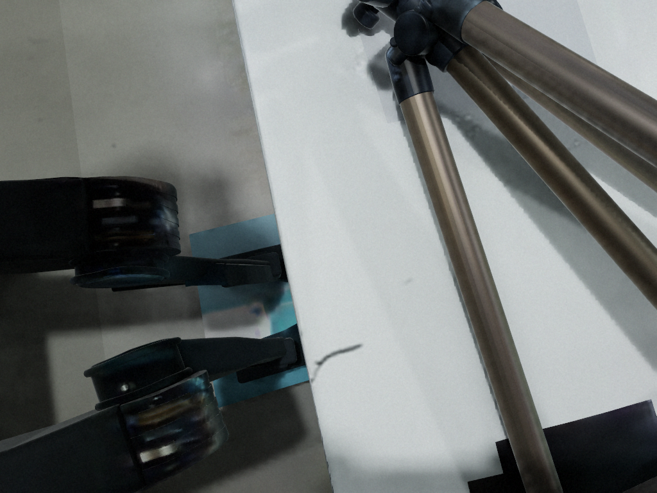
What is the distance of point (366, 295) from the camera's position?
31.2 cm

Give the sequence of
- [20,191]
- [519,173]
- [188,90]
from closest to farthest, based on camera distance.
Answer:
[519,173] < [20,191] < [188,90]

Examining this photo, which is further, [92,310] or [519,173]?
[92,310]

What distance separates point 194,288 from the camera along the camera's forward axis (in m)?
1.03

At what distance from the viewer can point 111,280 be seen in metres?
0.52

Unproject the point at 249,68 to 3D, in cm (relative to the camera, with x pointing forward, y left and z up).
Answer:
(32.5, 5.0, 11.3)

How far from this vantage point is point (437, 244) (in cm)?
32.0

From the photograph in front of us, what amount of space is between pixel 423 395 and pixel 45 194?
0.40 meters

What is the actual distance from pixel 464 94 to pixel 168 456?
40.7 cm

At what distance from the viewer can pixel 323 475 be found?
1.00 m

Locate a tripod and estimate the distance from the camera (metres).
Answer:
[437,35], 0.267 metres

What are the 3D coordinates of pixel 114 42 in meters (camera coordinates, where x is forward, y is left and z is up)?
(1.084, 0.454, 0.434)

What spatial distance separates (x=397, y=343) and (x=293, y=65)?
7.35 inches

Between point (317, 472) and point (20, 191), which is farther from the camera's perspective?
point (317, 472)

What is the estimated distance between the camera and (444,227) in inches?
11.16

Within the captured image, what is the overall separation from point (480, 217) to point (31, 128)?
1033 millimetres

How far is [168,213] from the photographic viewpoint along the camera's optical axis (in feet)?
1.76

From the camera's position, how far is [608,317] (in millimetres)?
323
